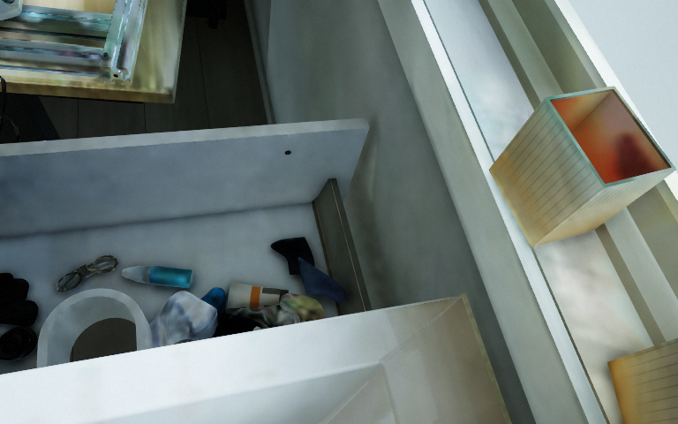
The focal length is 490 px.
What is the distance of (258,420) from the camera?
0.443 m

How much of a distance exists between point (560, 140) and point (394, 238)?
1.159ft

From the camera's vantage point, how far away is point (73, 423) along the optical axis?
37.7cm

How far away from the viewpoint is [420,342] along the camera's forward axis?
1.499 feet

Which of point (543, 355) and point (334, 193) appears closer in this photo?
point (543, 355)

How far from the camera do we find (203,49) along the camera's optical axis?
1.761 m

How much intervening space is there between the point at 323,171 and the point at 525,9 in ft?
1.176

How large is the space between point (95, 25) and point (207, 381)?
1.923 ft

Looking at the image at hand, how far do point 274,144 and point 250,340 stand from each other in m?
0.302

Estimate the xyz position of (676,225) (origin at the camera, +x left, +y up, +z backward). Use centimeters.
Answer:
(-24.5, -1.0, -35.4)

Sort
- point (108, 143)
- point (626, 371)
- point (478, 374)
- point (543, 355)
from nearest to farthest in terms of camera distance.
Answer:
point (626, 371)
point (543, 355)
point (478, 374)
point (108, 143)

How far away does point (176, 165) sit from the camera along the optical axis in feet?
2.113

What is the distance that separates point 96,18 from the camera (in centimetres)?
73.6

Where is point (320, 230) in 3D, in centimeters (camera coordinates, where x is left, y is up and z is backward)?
(2.9, -2.9, -78.6)

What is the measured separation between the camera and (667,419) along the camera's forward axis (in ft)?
0.934

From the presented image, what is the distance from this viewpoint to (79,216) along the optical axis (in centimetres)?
69.4

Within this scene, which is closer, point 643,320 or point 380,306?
point 643,320
